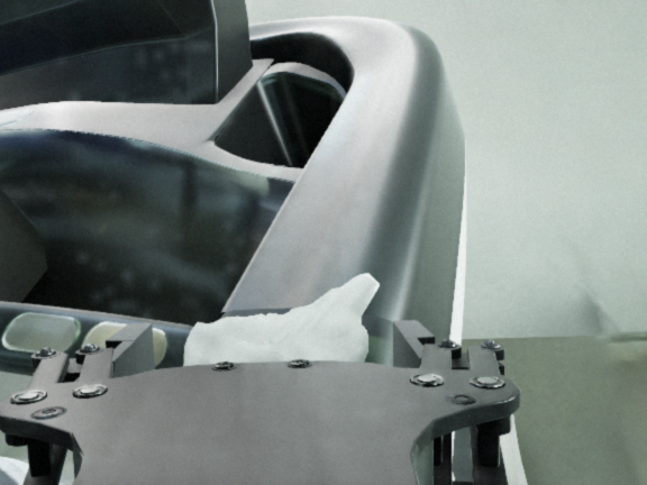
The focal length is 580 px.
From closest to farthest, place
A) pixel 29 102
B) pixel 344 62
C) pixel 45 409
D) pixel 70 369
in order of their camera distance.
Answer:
pixel 45 409
pixel 70 369
pixel 344 62
pixel 29 102

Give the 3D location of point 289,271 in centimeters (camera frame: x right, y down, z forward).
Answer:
(-1.5, 1.3, 25.5)

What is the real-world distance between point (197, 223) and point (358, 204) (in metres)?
0.180

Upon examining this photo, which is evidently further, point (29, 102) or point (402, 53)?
point (29, 102)

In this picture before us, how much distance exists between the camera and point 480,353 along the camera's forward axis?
0.455 ft

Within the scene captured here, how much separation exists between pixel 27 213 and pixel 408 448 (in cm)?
45.7

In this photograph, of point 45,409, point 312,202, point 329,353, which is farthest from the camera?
point 312,202

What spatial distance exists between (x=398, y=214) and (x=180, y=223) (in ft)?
0.680

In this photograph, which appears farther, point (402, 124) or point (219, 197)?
point (219, 197)

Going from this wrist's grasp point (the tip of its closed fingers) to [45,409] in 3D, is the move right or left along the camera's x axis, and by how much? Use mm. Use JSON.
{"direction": "left", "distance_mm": 31}

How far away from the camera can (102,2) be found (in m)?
0.533

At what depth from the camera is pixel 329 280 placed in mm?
232

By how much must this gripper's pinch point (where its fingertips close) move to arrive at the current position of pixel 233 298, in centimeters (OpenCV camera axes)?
(-2.4, -0.8, 7.4)

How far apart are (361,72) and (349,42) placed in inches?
2.75

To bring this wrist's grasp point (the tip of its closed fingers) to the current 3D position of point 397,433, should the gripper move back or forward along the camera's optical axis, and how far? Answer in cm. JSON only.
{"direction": "back", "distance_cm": 8.9}

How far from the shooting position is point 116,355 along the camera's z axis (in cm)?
13.7

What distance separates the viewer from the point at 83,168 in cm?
45.8

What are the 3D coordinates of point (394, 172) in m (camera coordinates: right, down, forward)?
(0.037, -0.036, 0.301)

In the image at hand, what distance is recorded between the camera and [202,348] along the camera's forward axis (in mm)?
169

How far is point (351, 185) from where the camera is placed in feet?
0.994

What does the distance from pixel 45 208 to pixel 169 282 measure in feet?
0.434

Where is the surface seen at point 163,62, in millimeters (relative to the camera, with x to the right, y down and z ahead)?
(-150, -169, 535)

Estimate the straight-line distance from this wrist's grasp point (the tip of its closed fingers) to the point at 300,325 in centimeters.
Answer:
1.1

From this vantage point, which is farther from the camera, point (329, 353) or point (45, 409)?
point (329, 353)

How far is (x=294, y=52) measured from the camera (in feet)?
1.948

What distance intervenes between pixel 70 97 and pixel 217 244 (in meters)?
0.266

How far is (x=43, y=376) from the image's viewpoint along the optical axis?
0.122 m
